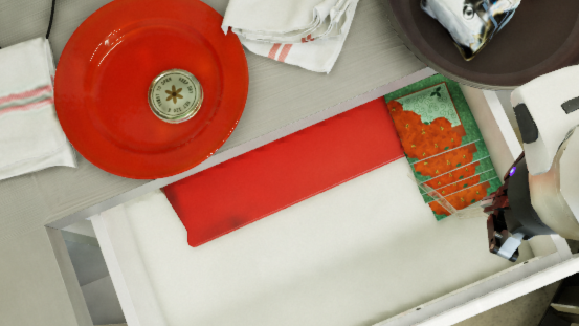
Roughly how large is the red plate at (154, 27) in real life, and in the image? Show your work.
Real size ≈ 25.7 cm
Opposite edges: (81, 155), (220, 15)
Size in pixels = √((220 − 81)² + (155 − 15)²) = 197 px
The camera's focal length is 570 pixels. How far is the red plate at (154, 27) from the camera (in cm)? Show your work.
Distance from the camera = focal length × real size / size in pixels = 570 × 25.7 / 197 = 74.4 cm
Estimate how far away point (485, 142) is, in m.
0.90
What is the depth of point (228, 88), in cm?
74.2
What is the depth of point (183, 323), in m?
0.90
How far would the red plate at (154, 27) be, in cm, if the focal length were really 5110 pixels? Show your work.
Distance from the camera = focal length × real size / size in pixels = 5110 × 25.7 / 197 = 666.6 cm
